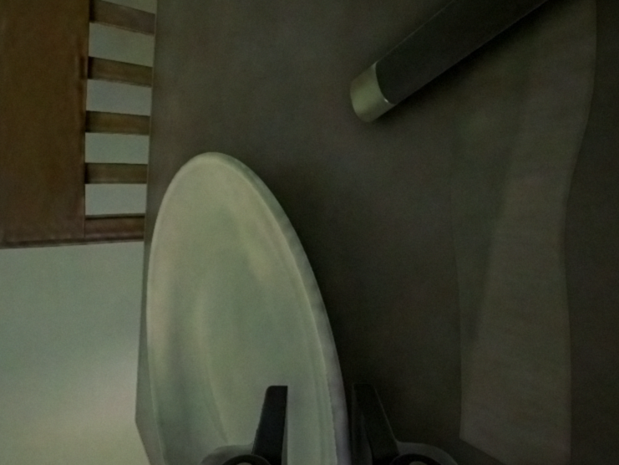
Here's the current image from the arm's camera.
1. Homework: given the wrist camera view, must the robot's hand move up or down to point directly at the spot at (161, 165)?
up
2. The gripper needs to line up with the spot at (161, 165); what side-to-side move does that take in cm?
13.3 cm to the left
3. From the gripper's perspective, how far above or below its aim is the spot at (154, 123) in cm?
15.8 cm up
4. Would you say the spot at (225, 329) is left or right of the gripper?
left
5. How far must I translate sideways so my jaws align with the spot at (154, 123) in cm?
14.8 cm to the left
